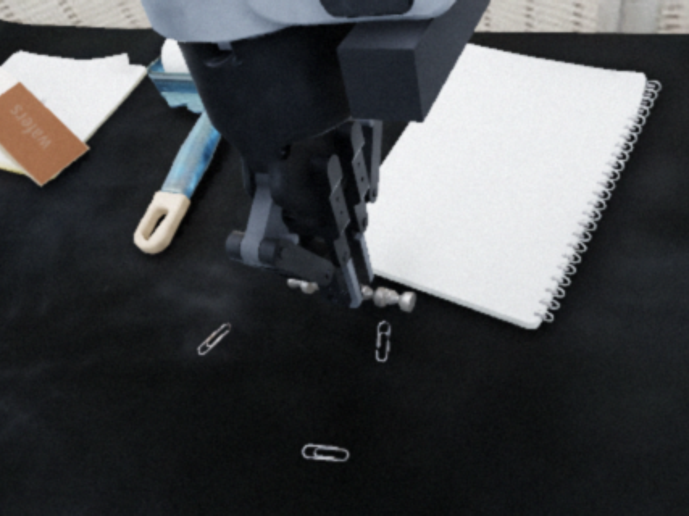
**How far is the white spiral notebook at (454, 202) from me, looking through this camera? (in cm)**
Estimated at 40.0 cm.

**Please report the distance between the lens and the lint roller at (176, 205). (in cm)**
Estimated at 45.6 cm.

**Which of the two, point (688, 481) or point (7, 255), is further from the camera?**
Point (7, 255), it's more distant.

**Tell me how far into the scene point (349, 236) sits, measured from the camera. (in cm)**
33.0 cm, roughly.

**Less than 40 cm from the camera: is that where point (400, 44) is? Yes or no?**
yes

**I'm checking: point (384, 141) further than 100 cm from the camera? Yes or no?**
no

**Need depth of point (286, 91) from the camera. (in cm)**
Close to 22.4 cm.

